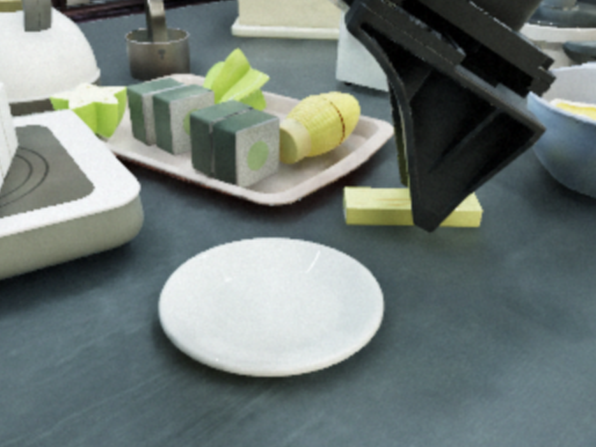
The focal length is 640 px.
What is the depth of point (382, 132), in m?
0.443
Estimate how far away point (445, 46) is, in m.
0.264
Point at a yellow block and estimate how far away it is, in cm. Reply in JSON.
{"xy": [389, 203], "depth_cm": 36.1}
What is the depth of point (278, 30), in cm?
69.1
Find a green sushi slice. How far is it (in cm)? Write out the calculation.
Position in the image: (199, 131)
Opposite edges: (191, 164), (227, 100)
Size in pixels = √((227 - 191)² + (164 - 100)²) = 73 px
Actual size ≈ 4.7 cm
Distance = focal length · actual size / size in pixels = 640 · 4.7 / 73 = 41.2 cm
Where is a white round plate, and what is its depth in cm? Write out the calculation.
Position in the image: (236, 287)
Opposite edges: (158, 307), (383, 307)
Size in pixels = 383 - 158 = 225 px
Actual size ≈ 9.8 cm
Distance = focal length · actual size / size in pixels = 640 · 9.8 / 225 = 27.9 cm
